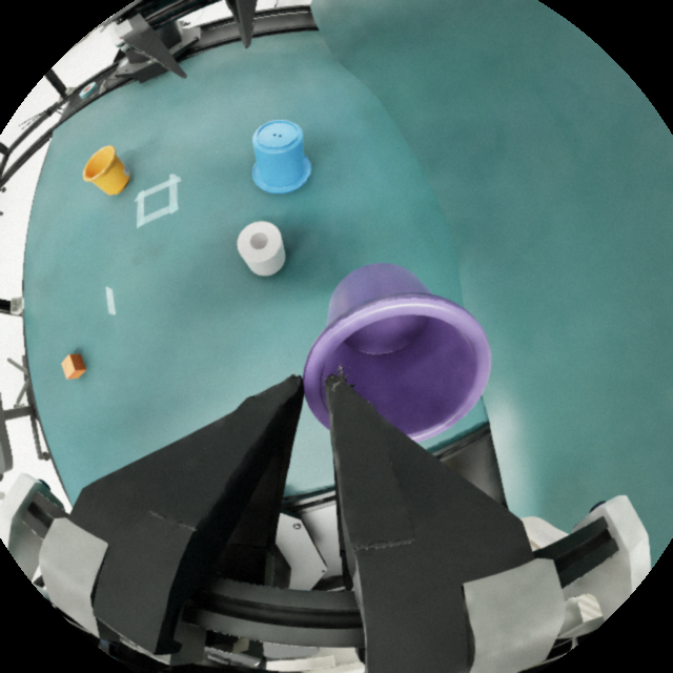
Does the camera see the orange cup at x=116, y=171 from a shorter distance than the spot at x=573, y=198?
1. Yes 2. No
Answer: 2
please estimate depth for the spot at x=528, y=393
1. 25 centimetres 2. 12 centimetres 3. 52 centimetres 4. 107 centimetres
Answer: 1
Depth comparison between the spot at x=393, y=408 and the blue cup at x=285, y=148: which is farther?
1. the spot at x=393, y=408 2. the blue cup at x=285, y=148
Answer: 2
Tell me how far into the scene the spot at x=247, y=342 sits, measured from the camera.
1. 28 centimetres 2. 16 centimetres
Answer: 1
